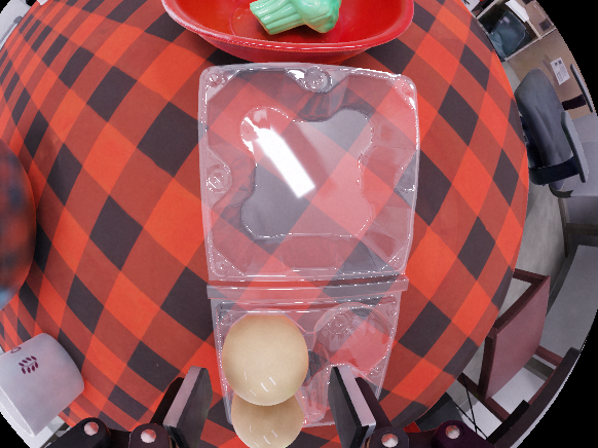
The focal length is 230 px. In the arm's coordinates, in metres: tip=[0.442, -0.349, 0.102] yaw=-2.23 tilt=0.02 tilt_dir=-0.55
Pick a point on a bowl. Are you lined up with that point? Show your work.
Bowl: at (12, 180)
Where the gripper would land: (270, 325)
Offset right in the image ≈ -0.201 m
Offset up in the image ≈ 0.099 m
Image right, in the arm's axes = (cos(yaw), sin(yaw)) = (cos(-2.23), sin(-2.23)) = (-0.612, -0.790)
Image up, in the arm's axes = (-sin(yaw), cos(yaw)) = (0.790, -0.612)
Move = offset right × image right + offset up × image up = -0.201 × (-0.612, -0.790) + 0.099 × (0.790, -0.612) = (0.201, 0.098) m
Goal = tip + move = (0.442, -0.349) + (0.201, 0.098) = (0.643, -0.251) m
Distance to move = √(0.201² + 0.098²) = 0.224 m
Lined up (within 0.02 m)? 0.224 ≥ 0.02, so no
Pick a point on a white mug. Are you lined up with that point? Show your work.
White mug: at (54, 361)
Where the gripper would land: (270, 325)
Offset right in the image ≈ -0.213 m
Offset up in the image ≈ -0.074 m
Image right, in the arm's axes = (cos(yaw), sin(yaw)) = (cos(-2.23), sin(-2.23)) = (-0.612, -0.790)
Image up, in the arm's axes = (-sin(yaw), cos(yaw)) = (0.790, -0.612)
Move = offset right × image right + offset up × image up = -0.213 × (-0.612, -0.790) + (-0.074) × (0.790, -0.612) = (0.072, 0.214) m
Goal = tip + move = (0.442, -0.349) + (0.072, 0.214) = (0.514, -0.135) m
Distance to move = √(0.072² + 0.214²) = 0.226 m
Lined up (within 0.02 m)? 0.226 ≥ 0.02, so no
